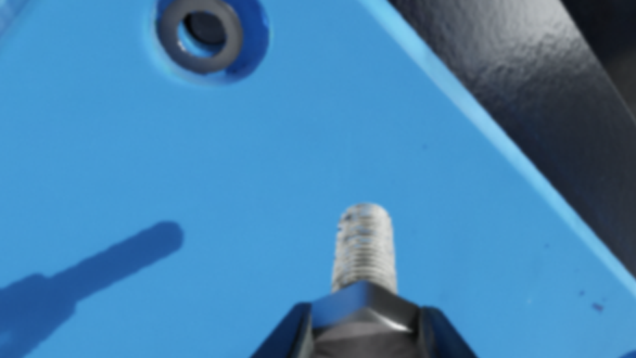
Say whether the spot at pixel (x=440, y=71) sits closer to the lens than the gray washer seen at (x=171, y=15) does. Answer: no
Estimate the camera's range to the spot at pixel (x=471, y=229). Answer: 0.233 m
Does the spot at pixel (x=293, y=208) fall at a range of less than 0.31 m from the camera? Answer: yes
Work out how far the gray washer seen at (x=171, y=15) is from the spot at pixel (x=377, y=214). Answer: 0.106 m
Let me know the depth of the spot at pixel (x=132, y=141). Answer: 0.172 m
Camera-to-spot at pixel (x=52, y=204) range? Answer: 0.177 m
